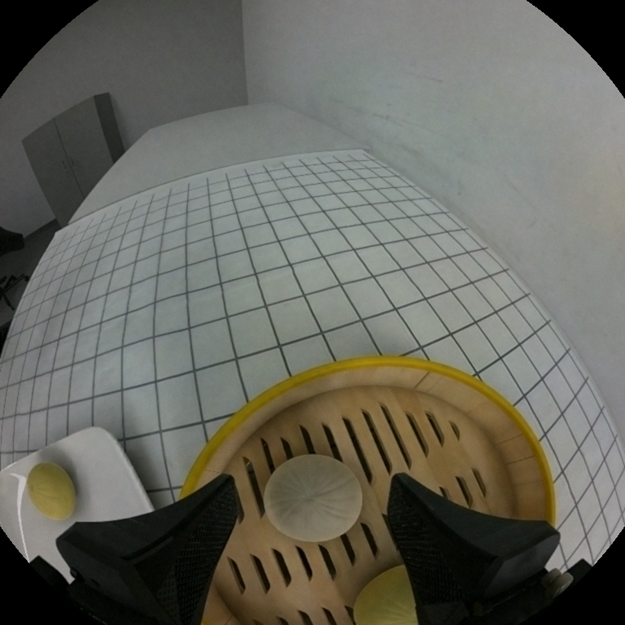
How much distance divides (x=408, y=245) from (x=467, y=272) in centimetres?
8.5

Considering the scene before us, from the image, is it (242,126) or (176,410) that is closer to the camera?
(176,410)

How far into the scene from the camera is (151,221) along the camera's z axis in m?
0.358

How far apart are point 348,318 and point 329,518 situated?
174 millimetres

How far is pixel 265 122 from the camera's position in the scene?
793 millimetres

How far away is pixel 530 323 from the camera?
0.237 m

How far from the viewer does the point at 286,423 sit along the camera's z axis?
0.157 m

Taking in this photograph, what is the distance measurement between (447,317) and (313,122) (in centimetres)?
88.4

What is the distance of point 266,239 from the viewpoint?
316 millimetres

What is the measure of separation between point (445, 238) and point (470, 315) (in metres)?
0.136

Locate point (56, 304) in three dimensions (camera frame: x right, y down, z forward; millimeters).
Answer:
(-377, -11, 252)

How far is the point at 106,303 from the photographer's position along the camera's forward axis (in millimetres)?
252

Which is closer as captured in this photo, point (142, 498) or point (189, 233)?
point (142, 498)

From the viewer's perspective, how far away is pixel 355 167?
47.3cm

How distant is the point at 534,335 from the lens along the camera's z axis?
0.226 meters

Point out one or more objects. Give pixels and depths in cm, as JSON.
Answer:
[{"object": "white steamed bun", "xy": [324, 492], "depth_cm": 10.2}]

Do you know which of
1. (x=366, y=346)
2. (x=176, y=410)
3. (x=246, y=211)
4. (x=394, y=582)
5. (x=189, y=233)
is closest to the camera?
(x=394, y=582)

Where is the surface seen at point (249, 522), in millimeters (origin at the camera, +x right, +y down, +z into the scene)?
(-37, 125, 117)
